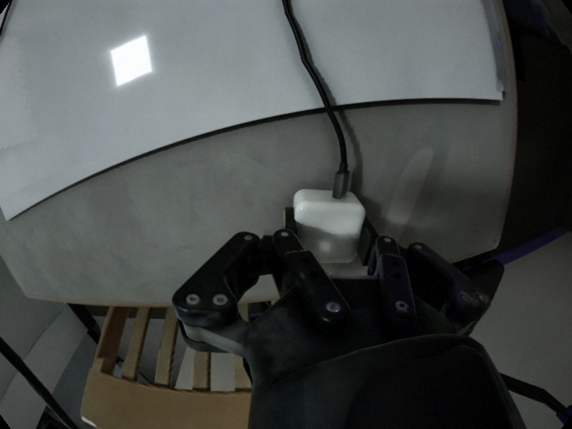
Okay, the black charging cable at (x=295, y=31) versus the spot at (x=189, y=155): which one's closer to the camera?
The black charging cable at (x=295, y=31)
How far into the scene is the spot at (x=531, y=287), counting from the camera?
About 85.0 centimetres
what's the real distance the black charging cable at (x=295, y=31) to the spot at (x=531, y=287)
About 172.8 centimetres
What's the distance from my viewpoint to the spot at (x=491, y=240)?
About 20.1 centimetres
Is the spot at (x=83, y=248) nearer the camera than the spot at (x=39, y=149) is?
No
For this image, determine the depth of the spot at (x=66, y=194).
About 16.7 centimetres
